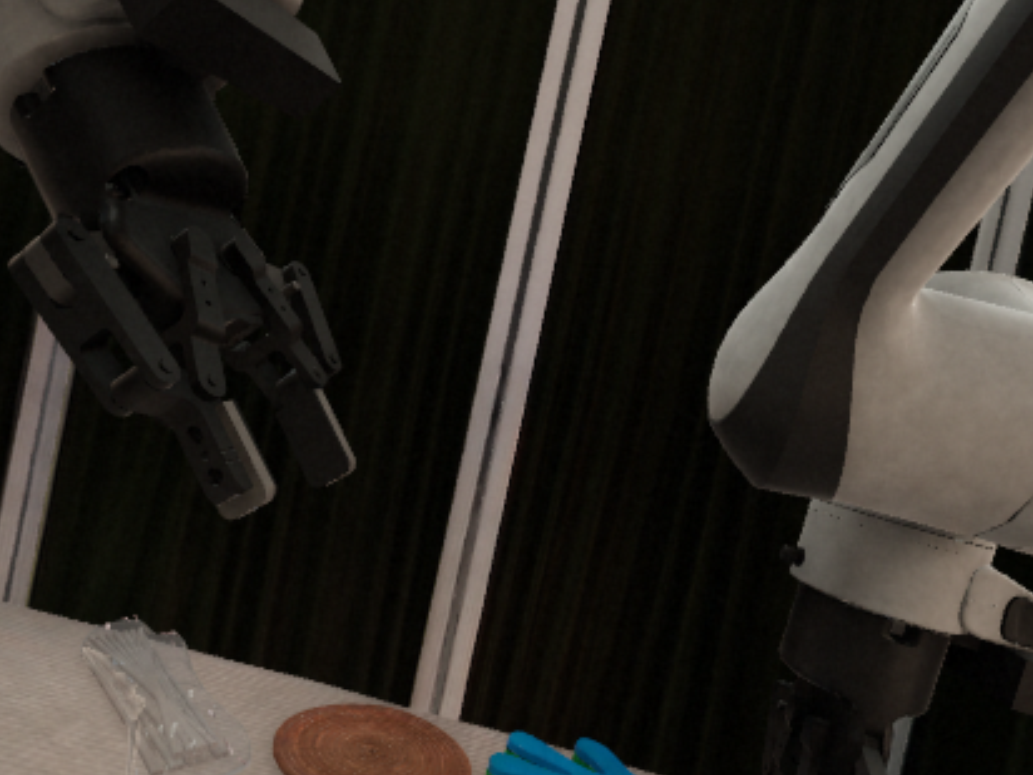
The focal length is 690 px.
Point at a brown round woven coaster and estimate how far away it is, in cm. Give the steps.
Location: (377, 773)
Endpoints: (273, 753), (470, 770)
Size in the image = sqrt((470 - 273)^2 + (770 - 753)^2) = 198 px
True size: about 15.9 cm
Distance from the camera = focal length * true size / size in the image = 690 * 15.9 / 198 = 55.4 cm
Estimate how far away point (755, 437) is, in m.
0.28
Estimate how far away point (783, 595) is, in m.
0.78
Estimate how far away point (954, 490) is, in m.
0.26
